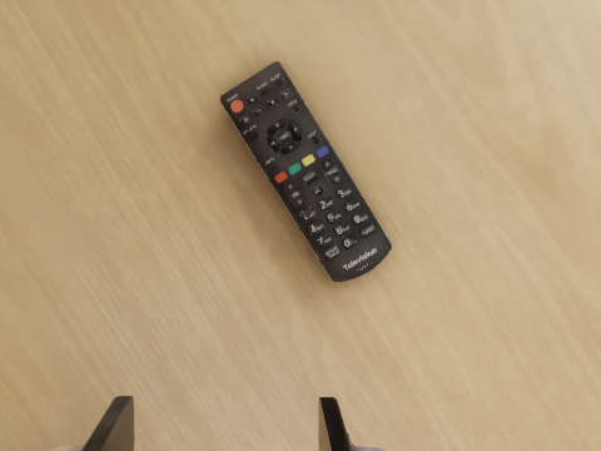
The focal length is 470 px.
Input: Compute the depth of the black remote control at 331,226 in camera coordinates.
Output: Close to 0.333 m.
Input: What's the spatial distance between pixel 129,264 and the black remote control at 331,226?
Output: Roughly 0.154 m.
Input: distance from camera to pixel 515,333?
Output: About 0.379 m from the camera.
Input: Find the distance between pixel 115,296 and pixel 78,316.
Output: Best guess: 0.033 m.
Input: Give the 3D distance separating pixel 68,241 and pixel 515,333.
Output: approx 0.350 m
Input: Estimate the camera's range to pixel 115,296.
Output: The camera is 0.346 m from pixel 115,296.
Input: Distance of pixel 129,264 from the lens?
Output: It's roughly 0.346 m from the lens.
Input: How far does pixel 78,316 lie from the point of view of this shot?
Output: Pixel 78,316 sits about 0.344 m away.
